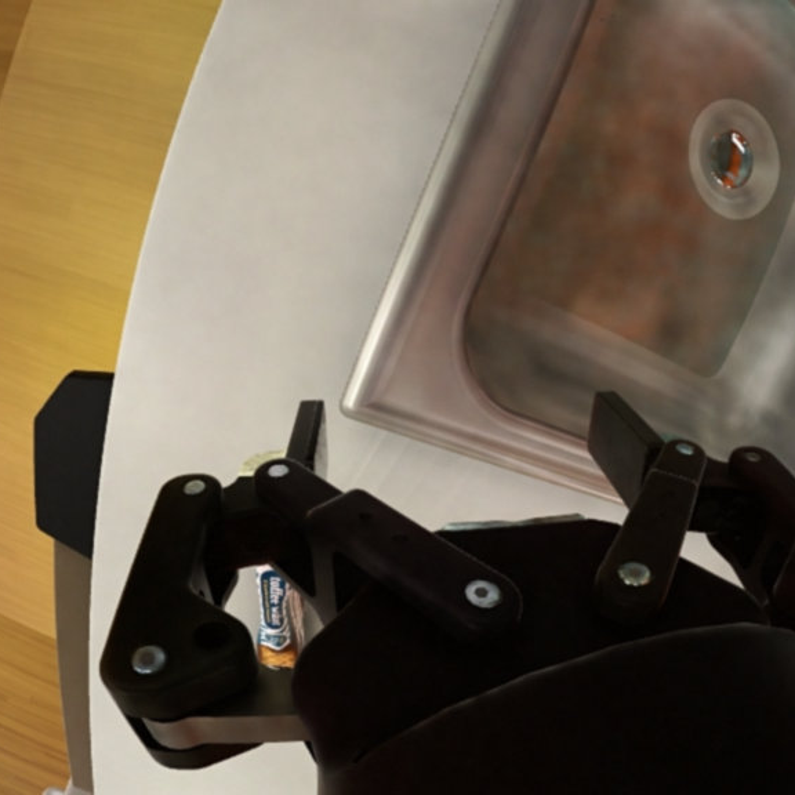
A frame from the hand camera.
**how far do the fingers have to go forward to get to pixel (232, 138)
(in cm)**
7.6 cm forward.

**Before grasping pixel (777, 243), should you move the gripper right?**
yep

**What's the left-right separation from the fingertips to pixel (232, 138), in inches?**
3.3 in to the left, roughly.

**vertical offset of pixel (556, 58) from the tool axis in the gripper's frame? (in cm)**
Go 12.9 cm up.

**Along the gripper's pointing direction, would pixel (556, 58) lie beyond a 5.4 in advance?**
nope

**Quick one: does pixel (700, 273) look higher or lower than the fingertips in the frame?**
In the frame, pixel (700, 273) appears higher than the fingertips.

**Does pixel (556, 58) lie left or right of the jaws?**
Pretty sure it's right.

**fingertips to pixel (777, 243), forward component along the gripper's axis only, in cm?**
Around 18.5 cm to go.

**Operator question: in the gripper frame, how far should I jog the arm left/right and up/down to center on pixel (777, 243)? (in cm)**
It's 29.7 cm to the right and 5.1 cm up.

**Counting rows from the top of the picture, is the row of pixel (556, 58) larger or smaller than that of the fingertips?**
The row number is smaller for pixel (556, 58).

